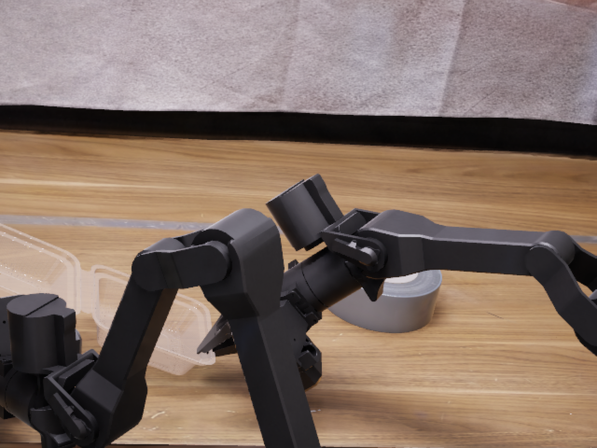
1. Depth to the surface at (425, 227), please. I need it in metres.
2.25
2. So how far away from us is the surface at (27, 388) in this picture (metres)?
2.10
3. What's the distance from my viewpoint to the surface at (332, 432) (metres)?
2.35
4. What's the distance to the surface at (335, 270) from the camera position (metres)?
2.29
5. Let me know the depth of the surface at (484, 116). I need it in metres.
2.98
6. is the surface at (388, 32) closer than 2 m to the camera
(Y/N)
N
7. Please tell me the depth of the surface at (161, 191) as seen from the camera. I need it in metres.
2.76
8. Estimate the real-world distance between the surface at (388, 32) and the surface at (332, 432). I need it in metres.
0.72
